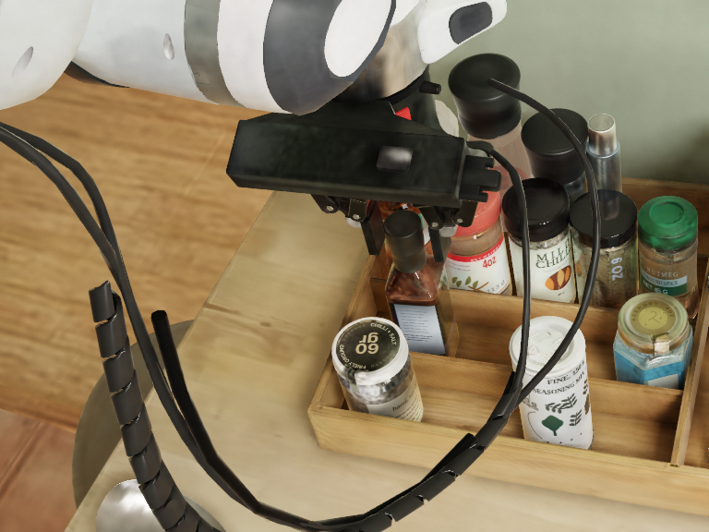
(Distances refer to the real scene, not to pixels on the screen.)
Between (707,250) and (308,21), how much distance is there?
1.681ft

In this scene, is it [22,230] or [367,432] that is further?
[22,230]

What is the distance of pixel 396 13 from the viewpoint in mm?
733

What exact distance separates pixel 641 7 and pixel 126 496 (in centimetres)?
51.5

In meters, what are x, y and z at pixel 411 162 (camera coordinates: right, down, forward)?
(0.032, -0.058, 0.731)

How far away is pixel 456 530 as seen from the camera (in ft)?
3.016

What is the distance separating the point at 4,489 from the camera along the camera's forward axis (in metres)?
2.172

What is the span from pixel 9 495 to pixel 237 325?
48.17 inches

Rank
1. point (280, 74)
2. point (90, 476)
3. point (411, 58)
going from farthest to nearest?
point (90, 476), point (411, 58), point (280, 74)

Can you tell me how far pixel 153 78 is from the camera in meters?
0.678

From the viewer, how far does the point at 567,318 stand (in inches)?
38.70

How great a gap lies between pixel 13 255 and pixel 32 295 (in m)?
0.126

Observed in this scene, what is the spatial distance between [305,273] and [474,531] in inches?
11.48

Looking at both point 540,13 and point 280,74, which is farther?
point 540,13

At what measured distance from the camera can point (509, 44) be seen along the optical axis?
101.9 cm

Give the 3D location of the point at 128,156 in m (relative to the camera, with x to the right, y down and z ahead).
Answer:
(-0.463, -0.225, 2.668)

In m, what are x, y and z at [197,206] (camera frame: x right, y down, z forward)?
(-0.307, -0.116, 2.532)

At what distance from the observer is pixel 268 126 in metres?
0.764

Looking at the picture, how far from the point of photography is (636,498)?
0.898 metres

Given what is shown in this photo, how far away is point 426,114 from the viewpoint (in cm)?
80.9

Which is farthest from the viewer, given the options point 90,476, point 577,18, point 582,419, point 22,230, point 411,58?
point 22,230

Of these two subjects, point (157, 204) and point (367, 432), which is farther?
point (157, 204)

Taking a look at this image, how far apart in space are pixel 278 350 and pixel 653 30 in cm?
38.5
